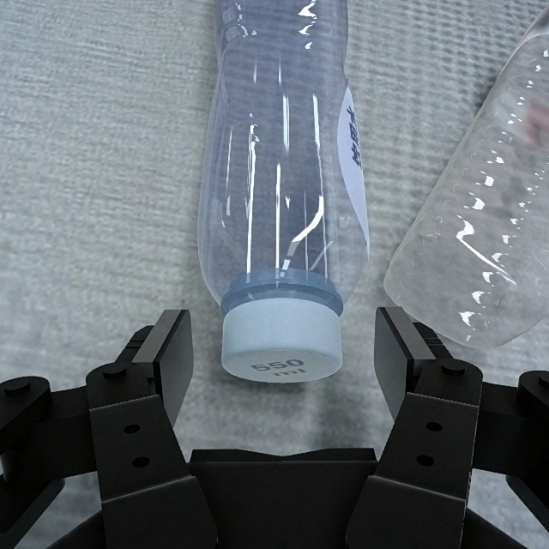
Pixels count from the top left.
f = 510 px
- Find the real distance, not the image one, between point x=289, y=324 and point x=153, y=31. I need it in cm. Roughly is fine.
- 19 cm
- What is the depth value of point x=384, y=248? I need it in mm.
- 212 mm
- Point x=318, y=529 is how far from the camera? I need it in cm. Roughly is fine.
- 7 cm
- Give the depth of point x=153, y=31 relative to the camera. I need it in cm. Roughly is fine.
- 25 cm
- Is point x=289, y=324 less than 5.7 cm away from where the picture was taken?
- no
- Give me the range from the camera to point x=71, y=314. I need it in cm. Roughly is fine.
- 18 cm
